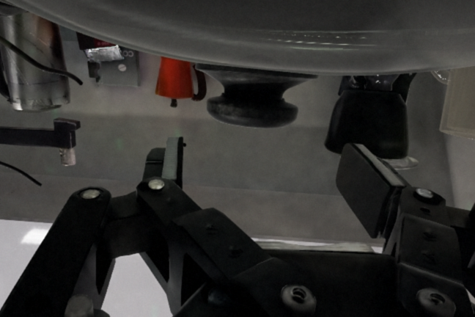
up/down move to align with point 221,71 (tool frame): 3.2 centimetres up
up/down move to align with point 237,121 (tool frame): 1.0 centimetres up
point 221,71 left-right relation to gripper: Left
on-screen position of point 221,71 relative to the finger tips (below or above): Above
